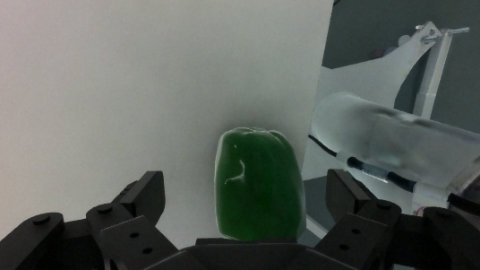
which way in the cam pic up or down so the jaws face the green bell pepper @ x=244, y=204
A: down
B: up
A
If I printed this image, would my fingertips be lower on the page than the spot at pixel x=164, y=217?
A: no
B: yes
A
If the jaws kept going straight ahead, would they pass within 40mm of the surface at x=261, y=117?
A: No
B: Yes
B
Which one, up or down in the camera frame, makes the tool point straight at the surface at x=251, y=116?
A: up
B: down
A
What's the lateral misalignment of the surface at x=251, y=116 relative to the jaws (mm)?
right: 5mm
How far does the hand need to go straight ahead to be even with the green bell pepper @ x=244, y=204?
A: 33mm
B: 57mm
A
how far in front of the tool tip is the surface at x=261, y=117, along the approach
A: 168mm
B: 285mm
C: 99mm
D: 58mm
C
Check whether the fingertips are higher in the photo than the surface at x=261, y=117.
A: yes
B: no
B
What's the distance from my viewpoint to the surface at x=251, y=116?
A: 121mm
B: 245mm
B
